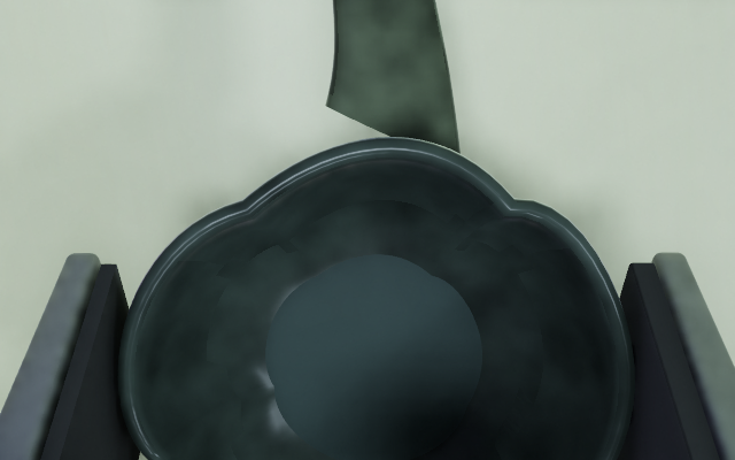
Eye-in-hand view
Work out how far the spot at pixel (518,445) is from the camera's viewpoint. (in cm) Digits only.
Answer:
12.6
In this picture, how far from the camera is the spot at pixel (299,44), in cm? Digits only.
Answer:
17.0
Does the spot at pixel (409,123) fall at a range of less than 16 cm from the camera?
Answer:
Yes
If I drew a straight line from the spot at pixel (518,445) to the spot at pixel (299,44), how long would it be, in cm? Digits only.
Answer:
8.8
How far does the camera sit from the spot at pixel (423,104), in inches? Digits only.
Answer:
4.5
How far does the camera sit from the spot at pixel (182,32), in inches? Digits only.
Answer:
6.7
